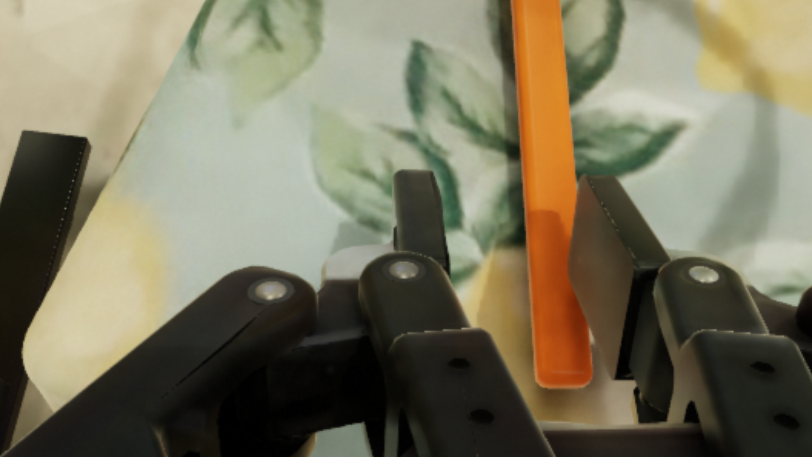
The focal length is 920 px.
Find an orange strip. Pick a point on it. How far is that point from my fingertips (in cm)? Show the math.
Where the fingertips would meet: at (500, 217), depth ≈ 17.4 cm
Orange strip: at (549, 206), depth ≈ 19.1 cm
Ahead = object depth − fingertip depth = 19.1 − 17.4 = 1.7 cm
Right of the fingertips ≈ 1.3 cm
Down from the fingertips ≈ -0.3 cm
Straight-line distance = √(ahead² + right² + down²) = √(1.7² + 1.3² + (-0.3)²) = 2.2 cm
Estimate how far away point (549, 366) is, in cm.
17.9
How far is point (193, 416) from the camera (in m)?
0.104
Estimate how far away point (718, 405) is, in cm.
9.6
